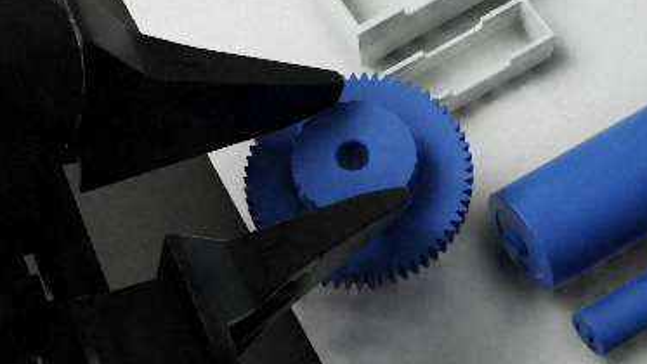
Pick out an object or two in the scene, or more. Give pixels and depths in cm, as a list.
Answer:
- thick blue cylinder (555, 247): 22.1 cm

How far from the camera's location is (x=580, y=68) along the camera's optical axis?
0.276m

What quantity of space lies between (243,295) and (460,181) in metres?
0.083

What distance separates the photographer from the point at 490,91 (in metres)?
0.276

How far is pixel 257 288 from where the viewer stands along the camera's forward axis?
16.0 centimetres

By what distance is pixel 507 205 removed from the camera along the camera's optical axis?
0.747ft

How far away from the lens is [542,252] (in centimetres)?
22.1

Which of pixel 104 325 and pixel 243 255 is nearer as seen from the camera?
pixel 104 325

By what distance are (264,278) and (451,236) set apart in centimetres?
6.9

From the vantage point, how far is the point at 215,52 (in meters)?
0.196

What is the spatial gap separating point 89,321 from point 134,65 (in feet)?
0.215

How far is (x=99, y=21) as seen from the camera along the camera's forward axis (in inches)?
6.90

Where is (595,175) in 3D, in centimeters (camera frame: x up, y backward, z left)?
(0.1, -22.5, -7.4)

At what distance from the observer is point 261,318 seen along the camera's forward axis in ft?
0.606

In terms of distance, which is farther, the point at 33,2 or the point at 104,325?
the point at 104,325

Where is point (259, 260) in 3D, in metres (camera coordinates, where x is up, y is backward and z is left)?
(-0.017, -0.165, 0.014)

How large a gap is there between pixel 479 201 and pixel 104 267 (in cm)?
13.0
